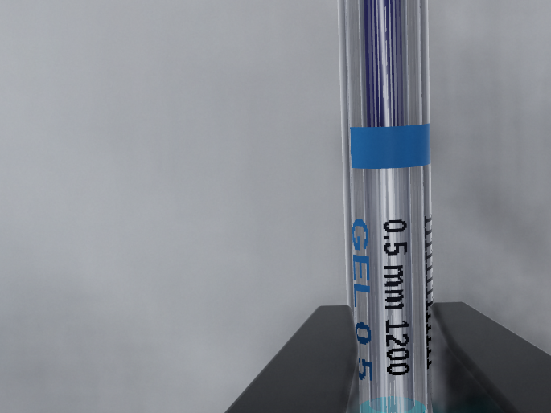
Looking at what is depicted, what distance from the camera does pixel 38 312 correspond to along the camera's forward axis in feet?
0.471

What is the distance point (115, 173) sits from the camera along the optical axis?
140 millimetres

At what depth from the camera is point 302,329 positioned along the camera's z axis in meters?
0.099

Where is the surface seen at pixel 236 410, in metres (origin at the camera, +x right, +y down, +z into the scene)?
(-0.003, 0.018, 0.078)

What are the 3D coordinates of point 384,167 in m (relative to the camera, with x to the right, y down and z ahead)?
(0.012, -0.004, 0.101)

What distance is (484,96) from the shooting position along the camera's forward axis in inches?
5.39

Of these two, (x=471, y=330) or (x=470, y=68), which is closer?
(x=471, y=330)

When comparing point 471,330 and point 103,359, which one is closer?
point 471,330

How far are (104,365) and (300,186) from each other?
0.042 meters

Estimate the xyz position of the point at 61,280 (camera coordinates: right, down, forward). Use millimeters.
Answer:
(-34, 12, 143)

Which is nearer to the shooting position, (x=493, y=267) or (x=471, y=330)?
(x=471, y=330)

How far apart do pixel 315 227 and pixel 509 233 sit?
0.097ft

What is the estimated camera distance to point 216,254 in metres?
0.141

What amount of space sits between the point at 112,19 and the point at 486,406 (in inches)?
3.32

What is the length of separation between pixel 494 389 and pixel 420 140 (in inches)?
1.24

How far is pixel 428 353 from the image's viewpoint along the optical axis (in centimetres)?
10.5

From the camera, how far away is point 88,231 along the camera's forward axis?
0.465 feet

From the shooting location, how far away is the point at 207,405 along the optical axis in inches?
5.69

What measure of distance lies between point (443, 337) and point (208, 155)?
0.184 feet

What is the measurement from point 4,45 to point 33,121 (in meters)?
0.012

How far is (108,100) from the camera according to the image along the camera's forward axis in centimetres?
13.9
